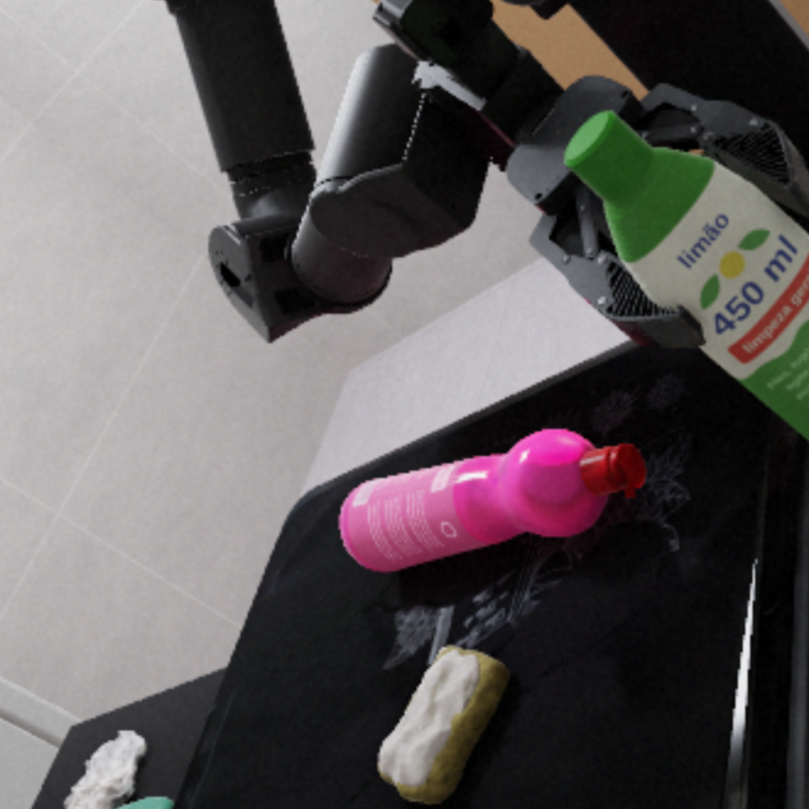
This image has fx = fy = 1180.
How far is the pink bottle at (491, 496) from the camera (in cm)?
79.6
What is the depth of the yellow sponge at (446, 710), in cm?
69.2
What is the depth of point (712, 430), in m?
0.74
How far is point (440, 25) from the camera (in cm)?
58.8
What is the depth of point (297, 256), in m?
0.91
